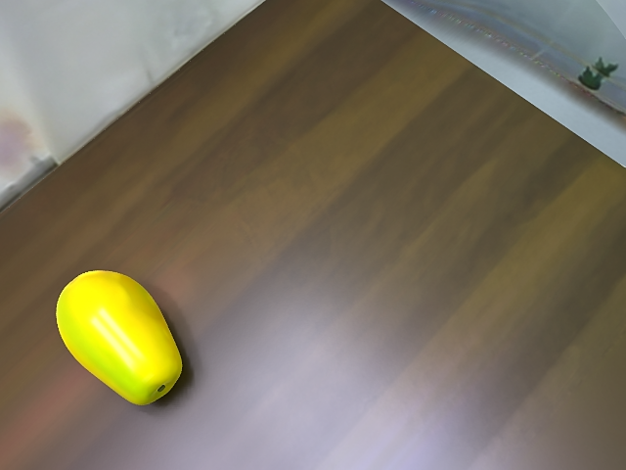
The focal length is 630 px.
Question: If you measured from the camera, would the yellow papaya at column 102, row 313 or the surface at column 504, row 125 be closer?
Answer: The yellow papaya at column 102, row 313

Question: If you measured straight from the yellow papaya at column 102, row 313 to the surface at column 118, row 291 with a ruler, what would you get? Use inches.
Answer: 0.8 in

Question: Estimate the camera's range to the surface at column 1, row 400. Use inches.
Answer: 19.3 in

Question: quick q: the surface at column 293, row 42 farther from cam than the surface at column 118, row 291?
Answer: Yes

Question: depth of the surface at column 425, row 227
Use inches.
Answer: 19.6 in

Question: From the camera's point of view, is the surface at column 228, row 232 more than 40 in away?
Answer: No

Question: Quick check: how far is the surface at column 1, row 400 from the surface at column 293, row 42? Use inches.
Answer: 15.7 in

